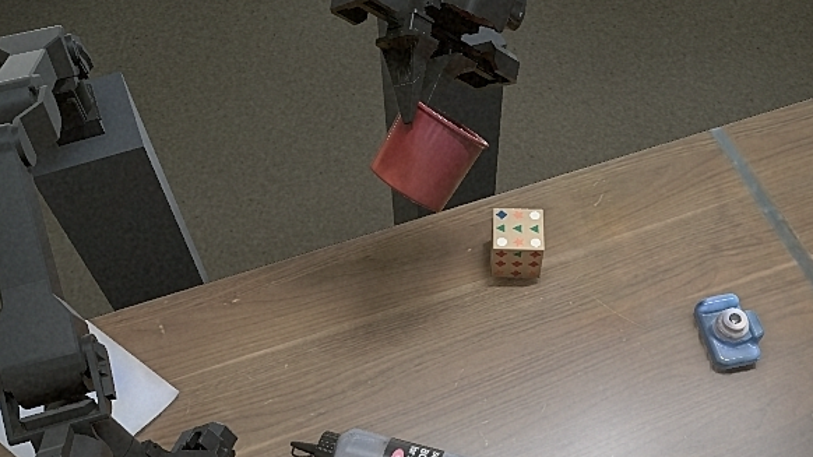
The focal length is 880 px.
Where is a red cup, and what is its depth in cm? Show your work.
Location: (401, 158)
Opposite edges: (388, 130), (462, 179)
Apparent size = √((462 - 388)² + (179 - 130)²) = 89 px
Actual size ≈ 8.2 cm
Distance from the camera = focal length · actual size / apparent size = 880 · 8.2 / 89 = 81.1 cm
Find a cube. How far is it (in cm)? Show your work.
Location: (521, 257)
Opposite edges: (517, 208), (517, 277)
Apparent size = 277 - 208 = 69 px
Actual size ≈ 7.9 cm
Distance from the camera = focal length · actual size / apparent size = 880 · 7.9 / 69 = 100.8 cm
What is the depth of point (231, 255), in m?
2.08
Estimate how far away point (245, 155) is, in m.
2.23
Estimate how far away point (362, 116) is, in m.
2.29
